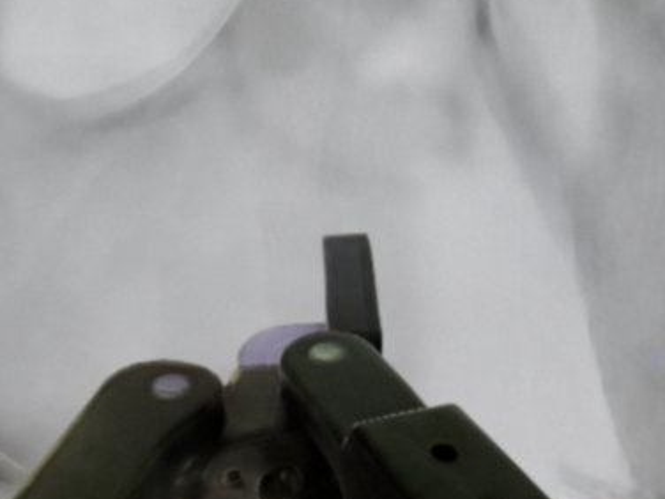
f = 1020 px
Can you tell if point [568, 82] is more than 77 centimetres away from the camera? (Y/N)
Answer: N
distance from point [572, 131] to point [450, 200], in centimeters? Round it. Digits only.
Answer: 7
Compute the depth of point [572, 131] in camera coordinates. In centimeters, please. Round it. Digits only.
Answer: 49
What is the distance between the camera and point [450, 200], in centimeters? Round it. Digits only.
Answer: 52
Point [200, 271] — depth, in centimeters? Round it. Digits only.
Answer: 42
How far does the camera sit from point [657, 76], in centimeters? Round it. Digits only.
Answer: 48
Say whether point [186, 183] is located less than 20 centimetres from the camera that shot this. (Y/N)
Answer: N
